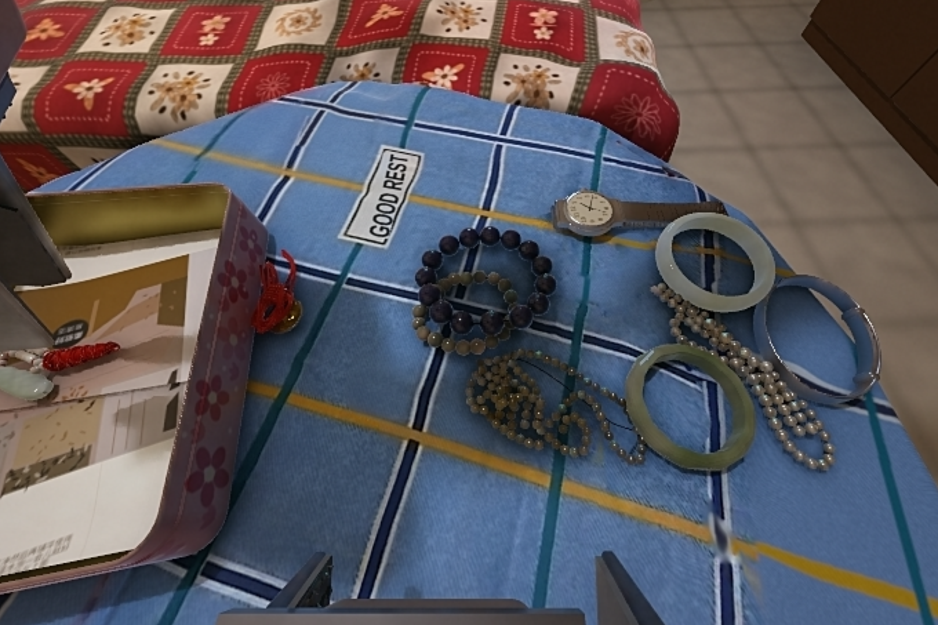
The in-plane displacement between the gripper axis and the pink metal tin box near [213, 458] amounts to 4.9 inches left and 0.9 inches up.
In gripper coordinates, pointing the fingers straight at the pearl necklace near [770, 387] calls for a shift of 6.4 inches right and 2.1 inches up.
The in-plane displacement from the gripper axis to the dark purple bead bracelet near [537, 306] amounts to 1.5 inches right and 3.9 inches up.
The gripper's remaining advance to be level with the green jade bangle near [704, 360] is 3.2 inches.
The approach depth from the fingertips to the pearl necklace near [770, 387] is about 3.1 inches.
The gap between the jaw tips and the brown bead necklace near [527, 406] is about 3.8 inches.
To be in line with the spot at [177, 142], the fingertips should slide 10.4 inches left.
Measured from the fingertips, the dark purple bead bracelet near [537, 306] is 5.6 inches away.
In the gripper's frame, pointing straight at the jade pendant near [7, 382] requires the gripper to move up.
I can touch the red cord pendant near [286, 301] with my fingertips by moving 4.7 inches left, 4.1 inches up and 4.2 inches forward.
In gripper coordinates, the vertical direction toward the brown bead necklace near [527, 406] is up.
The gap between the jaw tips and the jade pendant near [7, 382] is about 10.7 inches.
